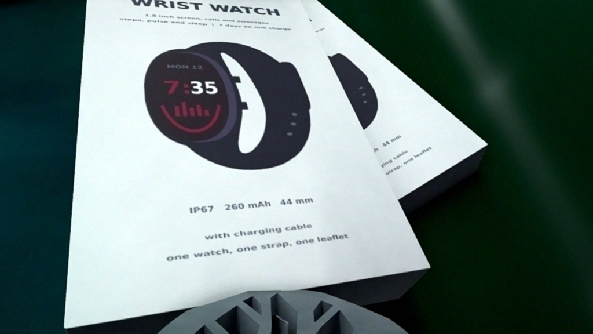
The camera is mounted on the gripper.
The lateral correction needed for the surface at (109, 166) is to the left.
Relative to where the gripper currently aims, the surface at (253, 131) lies one centimetre left and five centimetres up.
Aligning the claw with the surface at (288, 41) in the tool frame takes zero centimetres right and eight centimetres up.
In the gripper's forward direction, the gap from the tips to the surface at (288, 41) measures nine centimetres.
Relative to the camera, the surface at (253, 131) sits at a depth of fifteen centimetres.
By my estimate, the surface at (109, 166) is twelve centimetres from the camera.
